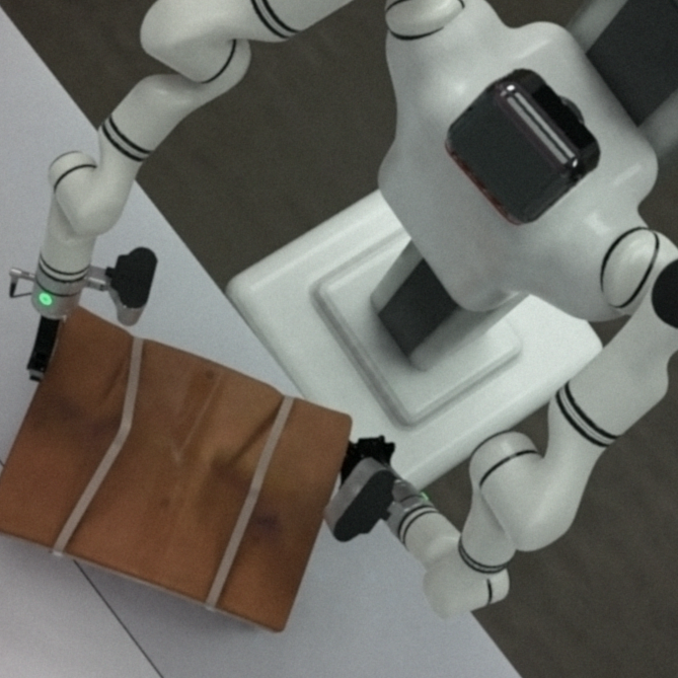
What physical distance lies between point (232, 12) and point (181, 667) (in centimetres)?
88.1

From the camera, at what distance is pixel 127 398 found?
1.64 metres

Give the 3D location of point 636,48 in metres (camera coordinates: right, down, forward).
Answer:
(0.276, -0.269, 1.247)

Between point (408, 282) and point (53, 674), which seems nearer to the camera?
point (53, 674)

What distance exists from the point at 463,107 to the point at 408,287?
0.87 m

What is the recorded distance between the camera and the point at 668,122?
1.28m

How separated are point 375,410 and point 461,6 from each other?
1.17 meters

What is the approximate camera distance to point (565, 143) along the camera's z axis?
3.752 ft

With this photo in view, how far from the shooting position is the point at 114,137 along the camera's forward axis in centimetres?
141.8

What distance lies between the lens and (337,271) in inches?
94.51

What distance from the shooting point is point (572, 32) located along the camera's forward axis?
1.34 metres

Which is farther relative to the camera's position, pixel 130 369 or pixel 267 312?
pixel 267 312

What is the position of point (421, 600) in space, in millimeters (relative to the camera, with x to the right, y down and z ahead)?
(112, 357, 1848)

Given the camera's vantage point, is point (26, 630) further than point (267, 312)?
No

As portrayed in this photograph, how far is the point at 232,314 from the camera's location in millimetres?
1896

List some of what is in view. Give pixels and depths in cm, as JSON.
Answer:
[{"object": "brown box", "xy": [228, 458], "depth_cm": 169.8}]

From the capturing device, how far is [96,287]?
1567 millimetres

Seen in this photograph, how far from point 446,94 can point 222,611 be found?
0.73 meters
